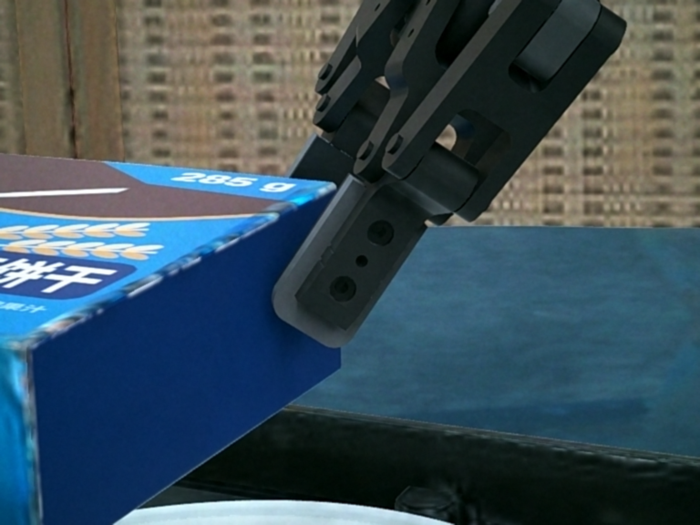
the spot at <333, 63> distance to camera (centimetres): 61.5
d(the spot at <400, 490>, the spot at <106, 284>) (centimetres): 23.5
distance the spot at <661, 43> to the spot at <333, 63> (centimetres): 72.5
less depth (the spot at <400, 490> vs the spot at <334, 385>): spot at <400, 490>
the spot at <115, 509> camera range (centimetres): 49.4
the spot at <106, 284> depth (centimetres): 49.5
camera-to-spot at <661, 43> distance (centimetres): 131.4
